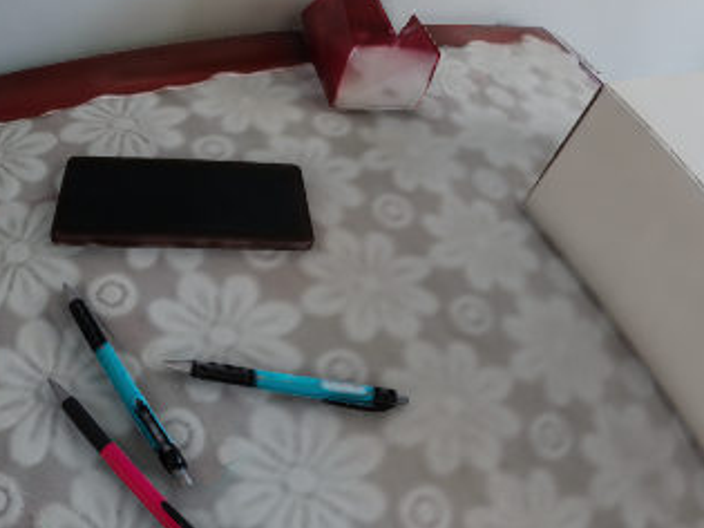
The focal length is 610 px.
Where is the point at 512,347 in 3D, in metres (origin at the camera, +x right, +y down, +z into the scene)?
(0.107, 0.055, 0.396)

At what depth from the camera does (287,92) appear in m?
0.50

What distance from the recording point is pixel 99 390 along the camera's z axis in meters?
0.30

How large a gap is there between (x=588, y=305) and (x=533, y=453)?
0.14 metres

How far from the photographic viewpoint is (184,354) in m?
0.33

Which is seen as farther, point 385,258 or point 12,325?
point 385,258

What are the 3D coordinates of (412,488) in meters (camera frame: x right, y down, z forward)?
(0.035, 0.122, 0.319)

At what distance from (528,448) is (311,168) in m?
0.25

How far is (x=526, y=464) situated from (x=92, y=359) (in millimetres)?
260

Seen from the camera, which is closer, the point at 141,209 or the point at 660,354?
the point at 141,209

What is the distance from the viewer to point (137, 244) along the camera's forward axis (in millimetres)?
362

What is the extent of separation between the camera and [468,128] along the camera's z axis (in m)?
0.53

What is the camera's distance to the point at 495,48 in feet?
2.11

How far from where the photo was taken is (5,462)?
0.27 m

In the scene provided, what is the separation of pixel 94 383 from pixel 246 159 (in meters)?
0.20

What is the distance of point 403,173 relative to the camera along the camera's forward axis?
1.546ft

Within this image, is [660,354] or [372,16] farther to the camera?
[372,16]
